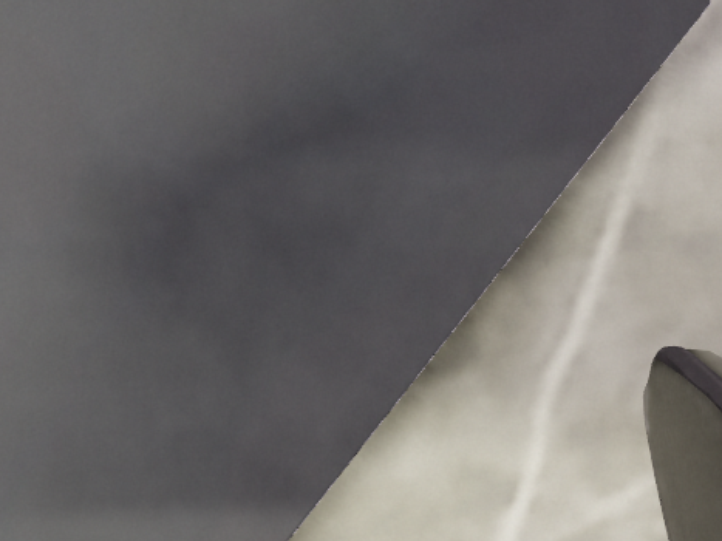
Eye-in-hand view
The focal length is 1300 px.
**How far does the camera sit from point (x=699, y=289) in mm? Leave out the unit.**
219

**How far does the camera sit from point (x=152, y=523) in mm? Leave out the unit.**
193

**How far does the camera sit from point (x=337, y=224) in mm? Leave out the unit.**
192

